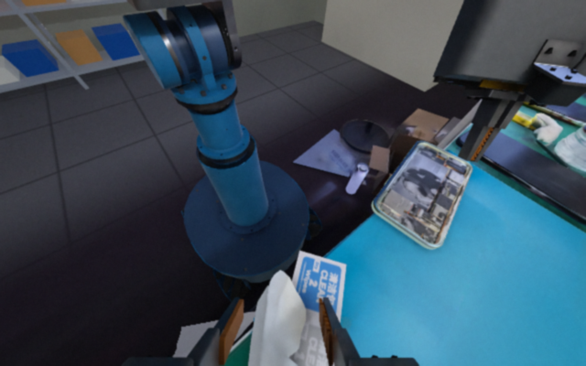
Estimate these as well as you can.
- Which is the closer of the two, the white wipe at x=277, y=340 or the white cylinder at x=356, y=179?
= white wipe
- Find the depth of the spot at pixel x=416, y=203. Use mm. Number only.
= 209
- Estimate depth: the spot at pixel x=493, y=363. Use mm. Number only.
= 137
